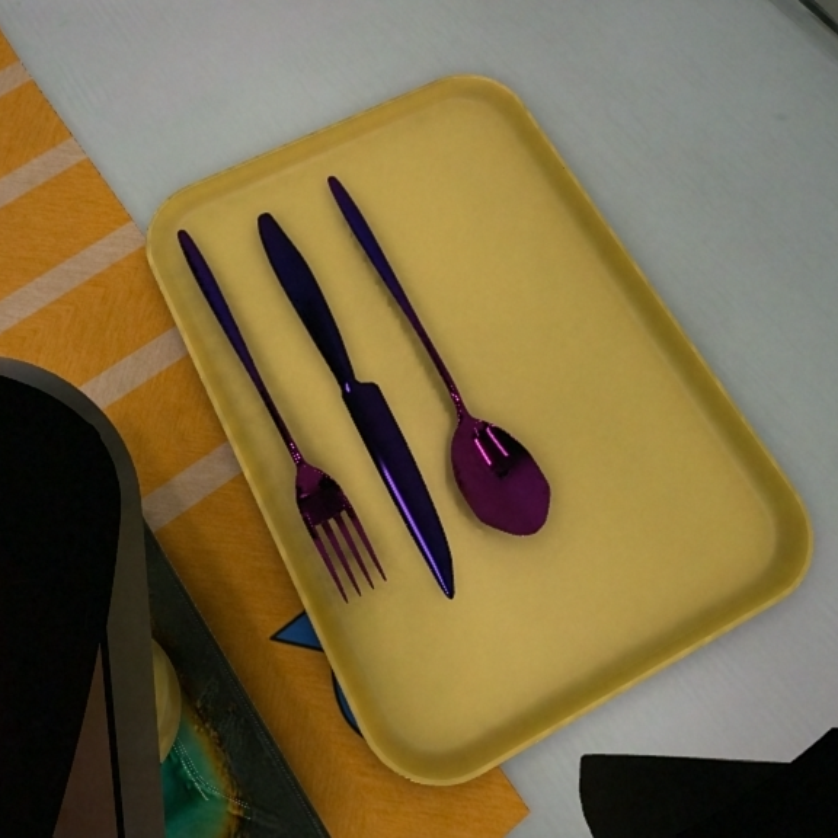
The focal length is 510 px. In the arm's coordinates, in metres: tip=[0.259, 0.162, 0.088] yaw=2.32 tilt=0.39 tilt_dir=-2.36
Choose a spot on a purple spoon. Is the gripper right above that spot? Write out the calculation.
Purple spoon: pixel (508, 475)
Going straight down, the gripper lands at: (368, 635)
Gap right in the image: about 0.067 m
Gap up in the image: about 0.072 m
Image right, in the arm's axes = (cos(yaw), sin(yaw)) = (cos(2.32), sin(2.32)) = (-0.681, 0.732)
Image up, in the arm's axes = (-sin(yaw), cos(yaw)) = (-0.732, -0.681)
Move = gap right * image right + gap up * image up = 0.067 * (-0.681, 0.732) + 0.072 * (-0.732, -0.681) = (-0.098, 0.000) m
Target = tip + move = (0.259, 0.162) + (-0.098, 0.000) = (0.161, 0.162) m
Length of the move = sqrt((-0.098)^2 + 0.000^2) = 0.098 m
Lined up (within 0.02 m)? 0.098 >= 0.02, so no
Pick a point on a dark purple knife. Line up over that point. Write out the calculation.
Dark purple knife: pixel (399, 467)
Going straight down, the gripper lands at: (368, 635)
Gap right in the image: about 0.016 m
Gap up in the image: about 0.076 m
Image right, in the arm's axes = (cos(yaw), sin(yaw)) = (cos(2.32), sin(2.32)) = (-0.681, 0.732)
Image up, in the arm's axes = (-sin(yaw), cos(yaw)) = (-0.732, -0.681)
Move = gap right * image right + gap up * image up = 0.016 * (-0.681, 0.732) + 0.076 * (-0.732, -0.681) = (-0.067, -0.040) m
Target = tip + move = (0.259, 0.162) + (-0.067, -0.040) = (0.192, 0.122) m
Length of the move = sqrt((-0.067)^2 + (-0.040)^2) = 0.078 m
Lined up before moving (within 0.02 m)? 0.078 >= 0.02, so no
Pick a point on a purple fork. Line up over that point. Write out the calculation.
Purple fork: pixel (329, 504)
Going straight down, the gripper lands at: (368, 635)
Gap right in the image: about -0.018 m
Gap up in the image: about 0.059 m
Image right, in the arm's axes = (cos(yaw), sin(yaw)) = (cos(2.32), sin(2.32)) = (-0.681, 0.732)
Image up, in the arm's axes = (-sin(yaw), cos(yaw)) = (-0.732, -0.681)
Move = gap right * image right + gap up * image up = -0.018 * (-0.681, 0.732) + 0.059 * (-0.732, -0.681) = (-0.031, -0.053) m
Target = tip + move = (0.259, 0.162) + (-0.031, -0.053) = (0.228, 0.109) m
Length of the move = sqrt((-0.031)^2 + (-0.053)^2) = 0.061 m
Lined up before moving (within 0.02 m)? 0.061 >= 0.02, so no
